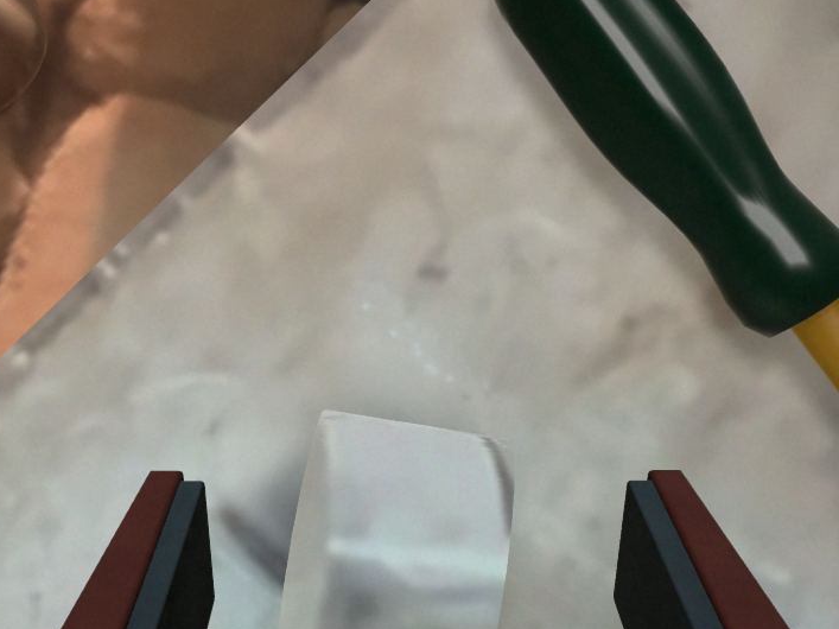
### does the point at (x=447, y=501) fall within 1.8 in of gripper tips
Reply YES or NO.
YES

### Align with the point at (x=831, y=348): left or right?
right

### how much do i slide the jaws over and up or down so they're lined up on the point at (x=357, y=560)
left: 0.3 in, down: 0.6 in

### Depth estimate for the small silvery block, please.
around 6.0 in

